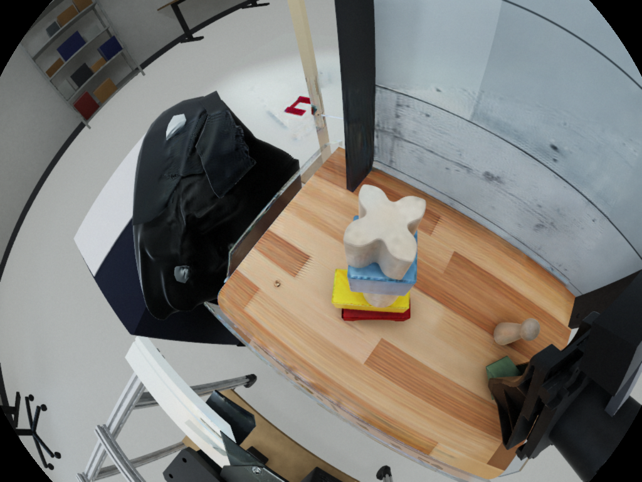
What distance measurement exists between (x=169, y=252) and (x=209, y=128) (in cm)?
22.4

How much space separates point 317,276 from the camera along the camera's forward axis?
0.258 meters

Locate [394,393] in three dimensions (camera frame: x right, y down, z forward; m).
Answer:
(0.070, 0.145, 0.199)

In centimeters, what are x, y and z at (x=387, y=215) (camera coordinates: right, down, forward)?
(2.3, -0.9, 8.2)

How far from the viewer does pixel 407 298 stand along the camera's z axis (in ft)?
0.584

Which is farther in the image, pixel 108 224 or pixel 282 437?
pixel 282 437

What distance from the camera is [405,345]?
0.710ft

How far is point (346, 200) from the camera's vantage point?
0.289 m

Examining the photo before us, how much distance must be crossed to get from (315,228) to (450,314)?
173 millimetres

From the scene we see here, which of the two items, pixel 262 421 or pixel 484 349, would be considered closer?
pixel 484 349

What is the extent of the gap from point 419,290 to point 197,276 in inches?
13.34

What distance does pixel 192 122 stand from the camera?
424 millimetres

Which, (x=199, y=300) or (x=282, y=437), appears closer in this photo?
(x=199, y=300)

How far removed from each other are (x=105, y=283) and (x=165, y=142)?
0.312 meters

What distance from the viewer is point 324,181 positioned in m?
0.304

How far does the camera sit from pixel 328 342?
229 mm

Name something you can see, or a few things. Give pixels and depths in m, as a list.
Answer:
- plain wooden toy [530,334]: 0.147 m
- red arch block [358,315]: 0.207 m
- wooden plus-shaped block [375,240]: 0.080 m

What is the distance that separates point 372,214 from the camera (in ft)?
0.273
